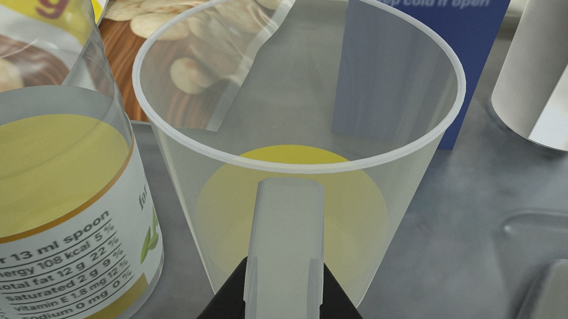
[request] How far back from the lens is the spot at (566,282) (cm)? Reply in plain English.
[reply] I'd estimate 18.5 cm.
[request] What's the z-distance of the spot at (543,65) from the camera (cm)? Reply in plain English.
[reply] It's about 24.3 cm away.
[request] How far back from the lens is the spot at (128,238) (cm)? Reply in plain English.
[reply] It's 16.2 cm away.
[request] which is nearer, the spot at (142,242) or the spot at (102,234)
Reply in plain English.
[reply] The spot at (102,234), it seems.
